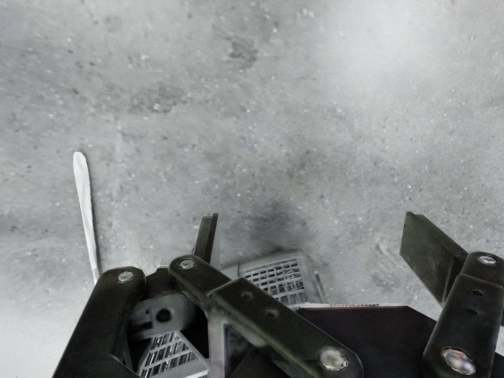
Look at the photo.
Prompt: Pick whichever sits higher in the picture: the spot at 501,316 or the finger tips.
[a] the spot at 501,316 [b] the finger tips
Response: [b] the finger tips

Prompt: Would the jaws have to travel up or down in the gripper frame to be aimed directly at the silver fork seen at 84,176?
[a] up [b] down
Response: [b] down

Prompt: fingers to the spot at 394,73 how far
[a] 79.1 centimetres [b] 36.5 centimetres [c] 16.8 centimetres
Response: [c] 16.8 centimetres

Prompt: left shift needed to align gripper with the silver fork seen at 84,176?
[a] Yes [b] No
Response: [a] Yes

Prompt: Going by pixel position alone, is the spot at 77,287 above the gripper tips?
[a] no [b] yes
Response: [a] no

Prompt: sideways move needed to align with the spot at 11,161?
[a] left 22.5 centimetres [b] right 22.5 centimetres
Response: [a] left 22.5 centimetres

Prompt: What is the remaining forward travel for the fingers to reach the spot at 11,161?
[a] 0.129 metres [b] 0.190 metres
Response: [a] 0.129 metres

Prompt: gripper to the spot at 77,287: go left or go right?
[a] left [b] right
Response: [a] left

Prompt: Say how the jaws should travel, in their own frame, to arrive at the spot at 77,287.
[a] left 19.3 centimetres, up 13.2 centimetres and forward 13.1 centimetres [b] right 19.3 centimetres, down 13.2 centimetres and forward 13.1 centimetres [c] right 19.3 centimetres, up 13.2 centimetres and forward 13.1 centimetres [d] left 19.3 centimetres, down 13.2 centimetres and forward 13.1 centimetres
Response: [d] left 19.3 centimetres, down 13.2 centimetres and forward 13.1 centimetres

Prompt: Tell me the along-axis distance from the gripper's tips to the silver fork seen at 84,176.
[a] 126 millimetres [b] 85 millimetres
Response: [a] 126 millimetres

